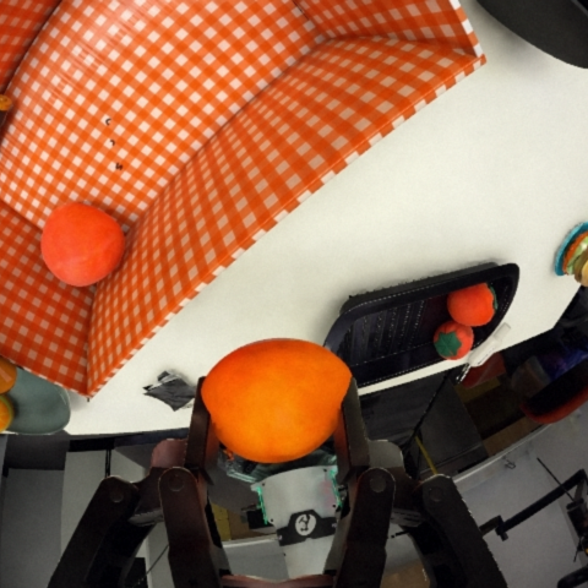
Prompt: Is the fingertip distance to the battery shorter than 40 cm?
Response: Yep

Prompt: Is the separation between the orange-red fruit at (87, 255) and the tool tip below 26 cm?
Response: Yep

